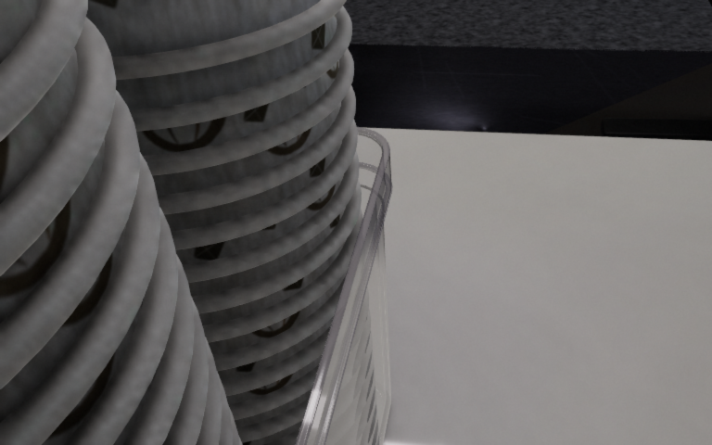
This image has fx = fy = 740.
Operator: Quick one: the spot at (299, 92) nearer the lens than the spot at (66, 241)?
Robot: no
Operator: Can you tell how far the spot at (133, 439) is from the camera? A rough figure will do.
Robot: 0.09 m
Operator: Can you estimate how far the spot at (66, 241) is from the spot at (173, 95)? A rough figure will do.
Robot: 0.08 m
